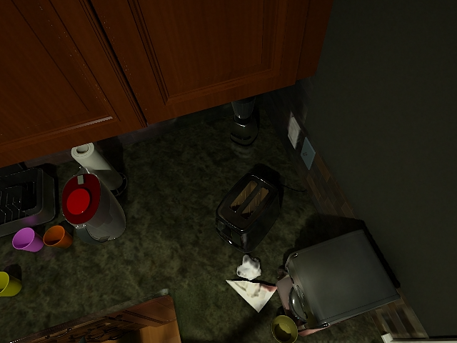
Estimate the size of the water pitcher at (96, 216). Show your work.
True size ≈ 28.2 cm
Edge pixels: (68, 179), (113, 239)
Size in pixels = √((113 − 68)² + (239 − 179)²) = 75 px
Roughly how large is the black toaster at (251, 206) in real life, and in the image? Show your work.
True size ≈ 28.1 cm
Edge pixels: (226, 242), (269, 182)
Size in pixels = √((269 − 226)² + (242 − 182)²) = 74 px
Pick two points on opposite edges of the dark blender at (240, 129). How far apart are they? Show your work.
True size ≈ 12.9 cm
Edge pixels: (229, 129), (257, 129)
Size in pixels = 257 − 229 = 28 px
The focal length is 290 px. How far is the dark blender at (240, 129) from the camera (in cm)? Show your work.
Depth = focal length × true size ÷ size in pixels = 290 × 12.9 ÷ 28 = 133.6 cm
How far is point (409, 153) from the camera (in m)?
0.580
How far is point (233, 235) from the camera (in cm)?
103.2
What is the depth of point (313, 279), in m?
0.715
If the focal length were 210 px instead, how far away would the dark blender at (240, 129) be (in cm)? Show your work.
Depth = focal length × true size ÷ size in pixels = 210 × 12.9 ÷ 28 = 96.8 cm
